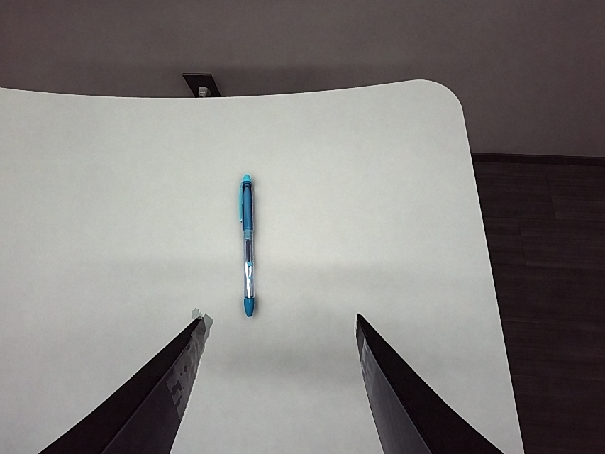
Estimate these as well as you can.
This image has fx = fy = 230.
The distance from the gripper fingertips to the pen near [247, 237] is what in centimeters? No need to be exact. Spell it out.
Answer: Fourteen centimetres.
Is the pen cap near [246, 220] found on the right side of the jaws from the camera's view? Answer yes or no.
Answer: No.
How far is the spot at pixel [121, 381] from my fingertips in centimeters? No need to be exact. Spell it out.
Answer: Twenty-two centimetres.
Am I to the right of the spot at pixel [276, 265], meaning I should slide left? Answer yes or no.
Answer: Yes.
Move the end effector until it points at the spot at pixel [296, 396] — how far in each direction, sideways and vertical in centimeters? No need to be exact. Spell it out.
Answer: One centimetre to the right / fifteen centimetres down.
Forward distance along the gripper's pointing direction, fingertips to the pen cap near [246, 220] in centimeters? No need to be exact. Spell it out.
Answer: Fifteen centimetres.
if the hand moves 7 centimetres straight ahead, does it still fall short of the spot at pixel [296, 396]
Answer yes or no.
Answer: No.
